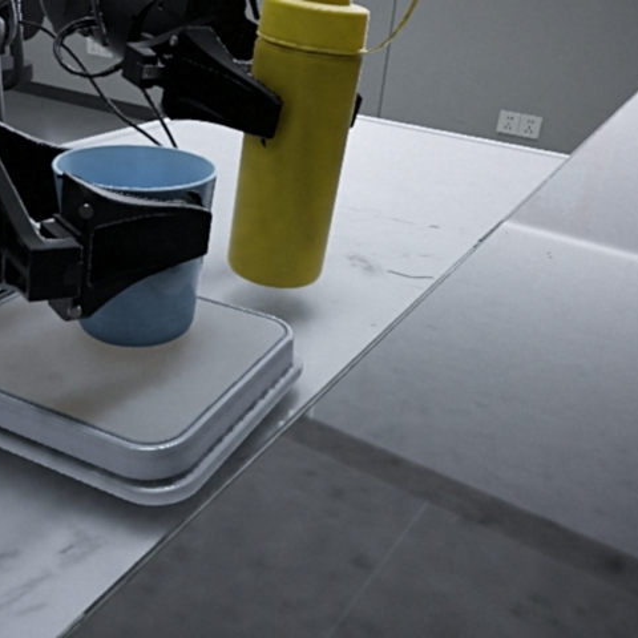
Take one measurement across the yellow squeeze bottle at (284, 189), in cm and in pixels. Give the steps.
Physical size: about 14.0 cm
Edges: (268, 286), (309, 50)
Size in the image = sqrt((309 - 268)^2 + (286 - 50)^2) = 240 px
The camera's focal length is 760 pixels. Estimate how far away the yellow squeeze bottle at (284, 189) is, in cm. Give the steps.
Distance from the camera = focal length * physical size / size in the image = 760 * 14.0 / 240 = 44.3 cm
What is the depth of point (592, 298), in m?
0.32
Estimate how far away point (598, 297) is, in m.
0.32
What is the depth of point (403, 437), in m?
0.22
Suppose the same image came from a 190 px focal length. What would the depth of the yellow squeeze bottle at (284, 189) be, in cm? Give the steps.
Distance from the camera = focal length * physical size / size in the image = 190 * 14.0 / 240 = 11.1 cm
